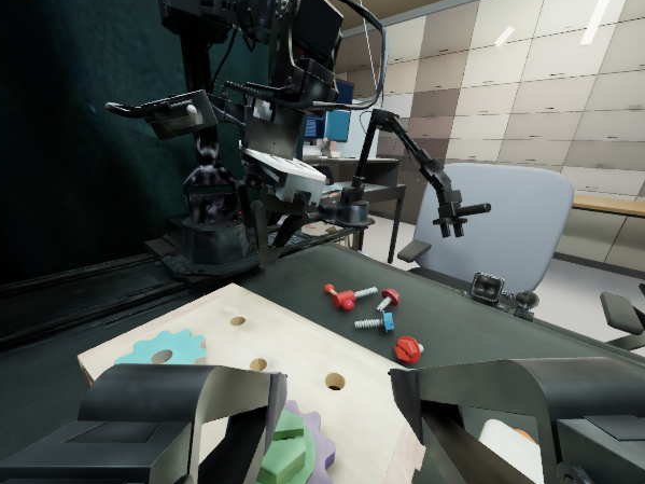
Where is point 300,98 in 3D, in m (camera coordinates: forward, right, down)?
(0.207, -0.017, -0.117)

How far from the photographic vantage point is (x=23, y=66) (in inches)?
15.25

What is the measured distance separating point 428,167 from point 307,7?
602 mm

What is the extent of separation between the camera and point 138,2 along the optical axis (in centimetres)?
47.7

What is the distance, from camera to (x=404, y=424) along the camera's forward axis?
5.37 inches

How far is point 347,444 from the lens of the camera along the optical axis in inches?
4.92

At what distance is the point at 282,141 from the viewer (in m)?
0.236

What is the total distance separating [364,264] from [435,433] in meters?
0.552

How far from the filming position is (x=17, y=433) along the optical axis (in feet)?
0.757

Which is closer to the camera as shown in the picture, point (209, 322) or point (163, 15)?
point (209, 322)

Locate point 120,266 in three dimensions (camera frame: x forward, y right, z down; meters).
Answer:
(0.533, -0.436, 0.055)

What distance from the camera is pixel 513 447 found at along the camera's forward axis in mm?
141

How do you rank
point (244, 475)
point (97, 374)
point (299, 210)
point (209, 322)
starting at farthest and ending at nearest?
point (299, 210) → point (209, 322) → point (97, 374) → point (244, 475)

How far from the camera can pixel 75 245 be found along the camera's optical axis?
0.510m

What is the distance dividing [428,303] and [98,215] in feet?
2.283

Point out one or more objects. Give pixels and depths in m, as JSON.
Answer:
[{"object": "red headed screw", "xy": [409, 347], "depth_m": 0.326}]

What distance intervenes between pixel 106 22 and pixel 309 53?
506mm

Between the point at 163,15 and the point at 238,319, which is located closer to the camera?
the point at 238,319
